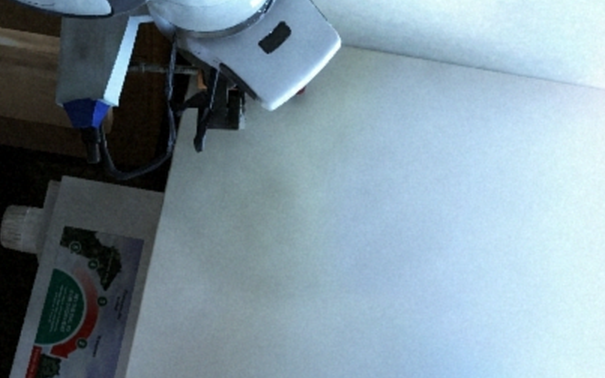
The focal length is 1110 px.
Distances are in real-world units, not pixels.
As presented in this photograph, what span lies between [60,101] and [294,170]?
23.0 centimetres

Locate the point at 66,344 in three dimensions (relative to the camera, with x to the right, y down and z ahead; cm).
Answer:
(-20.6, 13.6, 95.8)

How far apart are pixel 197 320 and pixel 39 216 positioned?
0.28 meters

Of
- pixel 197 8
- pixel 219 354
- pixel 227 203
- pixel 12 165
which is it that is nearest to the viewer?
pixel 197 8

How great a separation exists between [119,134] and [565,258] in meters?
0.83

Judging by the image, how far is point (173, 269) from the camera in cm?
82.3

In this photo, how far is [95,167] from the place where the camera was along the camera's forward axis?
171.7cm

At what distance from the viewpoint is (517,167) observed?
0.90 meters

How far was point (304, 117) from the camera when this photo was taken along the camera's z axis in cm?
89.7

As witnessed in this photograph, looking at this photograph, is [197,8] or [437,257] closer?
[197,8]

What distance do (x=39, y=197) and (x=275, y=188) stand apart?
90.4cm

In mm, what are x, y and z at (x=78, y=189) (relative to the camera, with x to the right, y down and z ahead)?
(-210, 1, 1028)

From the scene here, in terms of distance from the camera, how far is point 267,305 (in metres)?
0.82

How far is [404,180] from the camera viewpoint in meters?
0.88

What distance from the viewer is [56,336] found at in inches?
37.79

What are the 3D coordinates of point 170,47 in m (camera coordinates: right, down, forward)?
(-0.192, -0.207, 1.602)

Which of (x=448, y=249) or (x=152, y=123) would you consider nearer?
(x=448, y=249)

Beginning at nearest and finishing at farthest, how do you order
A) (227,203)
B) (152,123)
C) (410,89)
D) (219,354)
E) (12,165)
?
(219,354) → (227,203) → (410,89) → (152,123) → (12,165)

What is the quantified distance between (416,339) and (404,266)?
59 millimetres

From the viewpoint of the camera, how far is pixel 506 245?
867 mm

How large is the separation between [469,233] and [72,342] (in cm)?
35.7

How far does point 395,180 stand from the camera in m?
0.88

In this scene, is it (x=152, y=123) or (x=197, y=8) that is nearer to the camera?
(x=197, y=8)
